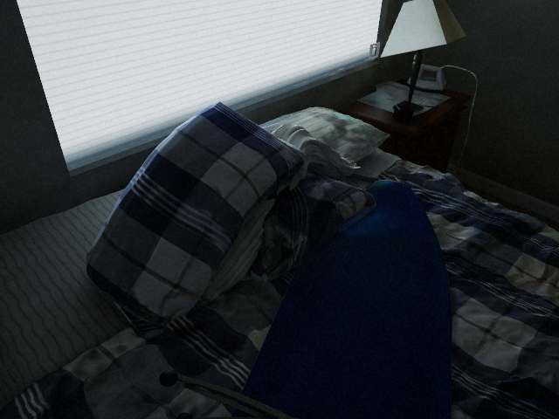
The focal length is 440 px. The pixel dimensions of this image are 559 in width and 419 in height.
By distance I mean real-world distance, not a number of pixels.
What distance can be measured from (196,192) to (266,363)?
41.0 centimetres

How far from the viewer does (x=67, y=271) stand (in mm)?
1156

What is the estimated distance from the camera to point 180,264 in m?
0.982

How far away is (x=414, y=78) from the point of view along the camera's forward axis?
2.104 meters

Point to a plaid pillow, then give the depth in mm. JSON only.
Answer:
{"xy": [311, 209], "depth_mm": 1223}

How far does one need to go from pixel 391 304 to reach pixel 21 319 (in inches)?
33.88

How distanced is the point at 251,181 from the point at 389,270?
42.3cm

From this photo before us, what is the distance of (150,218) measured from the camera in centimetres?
99.2

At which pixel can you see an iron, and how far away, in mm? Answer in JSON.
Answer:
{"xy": [437, 83], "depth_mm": 2382}

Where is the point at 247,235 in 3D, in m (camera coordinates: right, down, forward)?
(-0.084, 0.068, 1.165)

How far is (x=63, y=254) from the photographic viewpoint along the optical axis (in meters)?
1.210

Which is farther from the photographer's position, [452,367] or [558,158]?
[558,158]

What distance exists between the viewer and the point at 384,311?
1021mm

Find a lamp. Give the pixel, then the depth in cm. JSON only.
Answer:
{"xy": [429, 30], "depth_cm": 187.7}

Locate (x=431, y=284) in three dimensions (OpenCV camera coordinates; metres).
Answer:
(0.377, 0.185, 1.092)

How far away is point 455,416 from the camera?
83.6 cm

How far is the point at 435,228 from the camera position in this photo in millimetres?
1319

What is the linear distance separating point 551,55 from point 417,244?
1662 millimetres

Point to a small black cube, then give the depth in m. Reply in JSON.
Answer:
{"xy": [404, 113], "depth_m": 2.045}

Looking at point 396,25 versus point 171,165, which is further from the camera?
point 396,25

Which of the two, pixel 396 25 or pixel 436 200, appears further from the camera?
pixel 396 25
